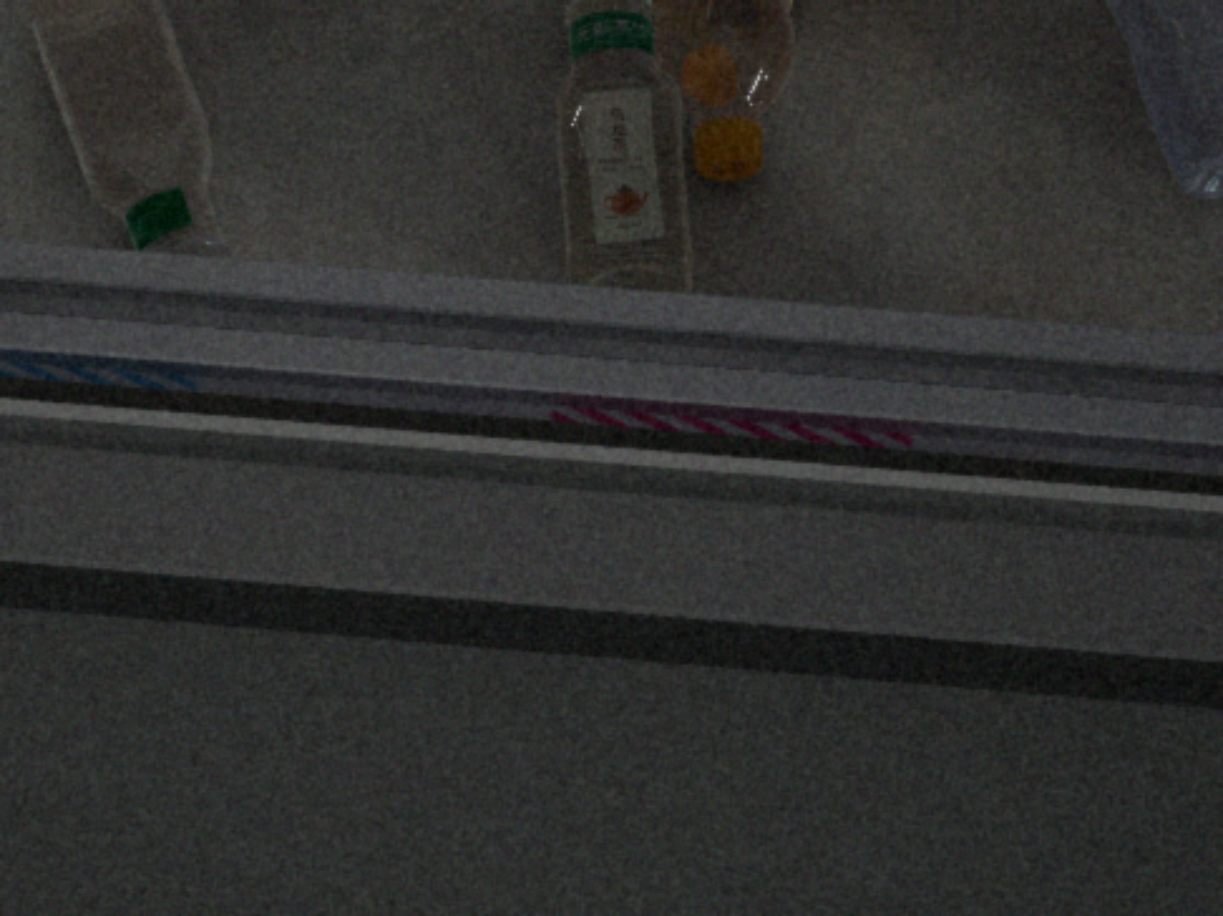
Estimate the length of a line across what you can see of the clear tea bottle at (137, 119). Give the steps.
Real span ≈ 5.9 cm
Edges: (73, 143), (197, 98)
Apparent span = sqrt((197 - 73)^2 + (143 - 98)^2) = 132 px
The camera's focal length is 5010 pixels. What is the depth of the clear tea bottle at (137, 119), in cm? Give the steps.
Distance from the camera = focal length * real span / apparent span = 5010 * 5.9 / 132 = 223.9 cm
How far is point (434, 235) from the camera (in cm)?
225.5
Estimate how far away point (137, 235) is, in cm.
222.3
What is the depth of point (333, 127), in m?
2.277
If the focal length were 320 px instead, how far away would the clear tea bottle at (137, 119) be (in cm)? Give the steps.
Distance from the camera = focal length * real span / apparent span = 320 * 5.9 / 132 = 14.3 cm
